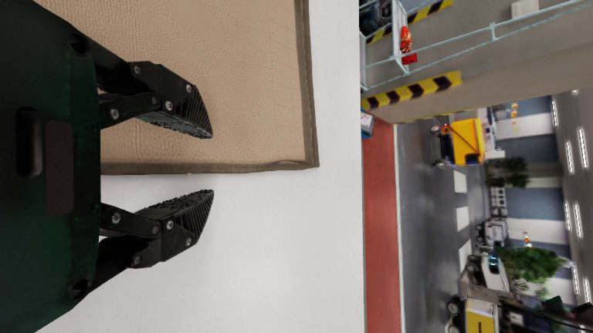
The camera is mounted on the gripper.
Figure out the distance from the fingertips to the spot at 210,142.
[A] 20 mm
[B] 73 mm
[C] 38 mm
[C]
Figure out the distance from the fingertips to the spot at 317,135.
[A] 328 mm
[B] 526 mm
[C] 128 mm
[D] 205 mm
[D]
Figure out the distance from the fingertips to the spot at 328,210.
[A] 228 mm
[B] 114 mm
[A]
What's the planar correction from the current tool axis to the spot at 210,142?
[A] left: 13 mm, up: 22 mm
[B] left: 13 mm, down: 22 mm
[A]
